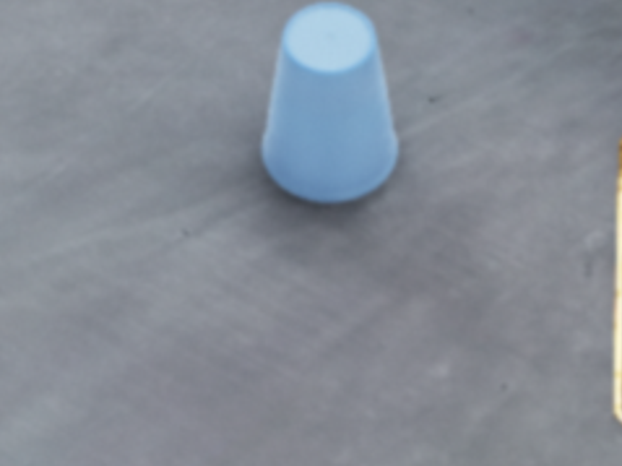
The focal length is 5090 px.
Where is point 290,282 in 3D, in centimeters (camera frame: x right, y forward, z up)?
(-1.3, 307.9, -3.0)

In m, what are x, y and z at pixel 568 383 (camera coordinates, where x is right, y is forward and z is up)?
(0.153, 3.031, -0.090)

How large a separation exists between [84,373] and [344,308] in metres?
0.163

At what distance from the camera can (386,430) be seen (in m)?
3.011

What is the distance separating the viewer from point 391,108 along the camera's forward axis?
3.163 meters

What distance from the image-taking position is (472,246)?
10.156ft

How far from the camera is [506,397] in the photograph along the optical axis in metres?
3.025

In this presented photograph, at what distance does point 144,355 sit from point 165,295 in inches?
1.83

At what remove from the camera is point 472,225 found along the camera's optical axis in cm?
310.5

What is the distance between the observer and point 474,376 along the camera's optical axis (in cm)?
303.5

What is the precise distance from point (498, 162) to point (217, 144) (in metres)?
0.174

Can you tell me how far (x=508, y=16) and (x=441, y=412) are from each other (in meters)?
0.311

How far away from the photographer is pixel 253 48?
319.3cm

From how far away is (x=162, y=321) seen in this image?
120.53 inches

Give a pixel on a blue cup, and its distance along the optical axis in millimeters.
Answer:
(337, 68), 3043 millimeters
